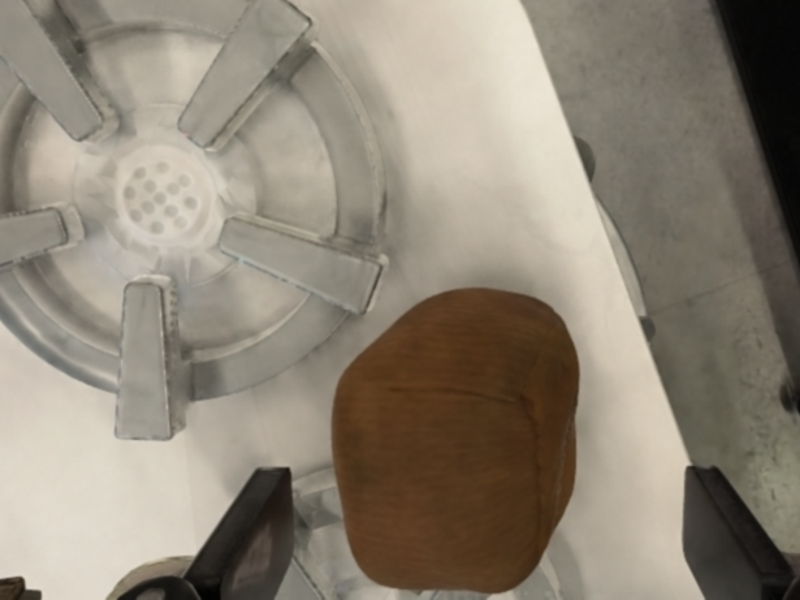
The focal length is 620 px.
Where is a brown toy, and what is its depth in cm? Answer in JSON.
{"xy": [458, 474], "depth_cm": 13.9}
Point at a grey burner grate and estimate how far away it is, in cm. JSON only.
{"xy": [102, 214], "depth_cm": 18.9}
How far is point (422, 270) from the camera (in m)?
0.205
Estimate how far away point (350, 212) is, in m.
0.190
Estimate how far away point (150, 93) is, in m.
0.189
